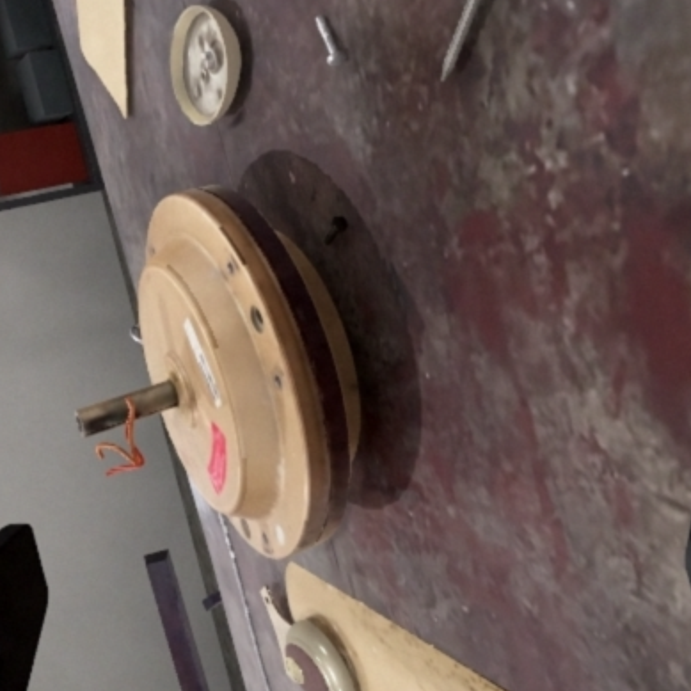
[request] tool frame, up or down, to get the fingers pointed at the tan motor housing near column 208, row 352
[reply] Down
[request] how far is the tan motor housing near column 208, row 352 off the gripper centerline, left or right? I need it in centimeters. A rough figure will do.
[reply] 7 centimetres left
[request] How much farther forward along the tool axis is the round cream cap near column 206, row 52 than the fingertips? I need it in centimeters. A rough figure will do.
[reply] 37 centimetres
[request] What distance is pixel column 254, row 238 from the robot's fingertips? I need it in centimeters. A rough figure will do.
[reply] 26 centimetres
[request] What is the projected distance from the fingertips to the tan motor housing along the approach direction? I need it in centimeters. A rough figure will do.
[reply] 23 centimetres
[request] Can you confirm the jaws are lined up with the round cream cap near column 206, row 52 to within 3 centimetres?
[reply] No
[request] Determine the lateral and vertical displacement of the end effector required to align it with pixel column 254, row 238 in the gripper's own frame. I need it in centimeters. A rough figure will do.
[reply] 5 centimetres left; 6 centimetres down
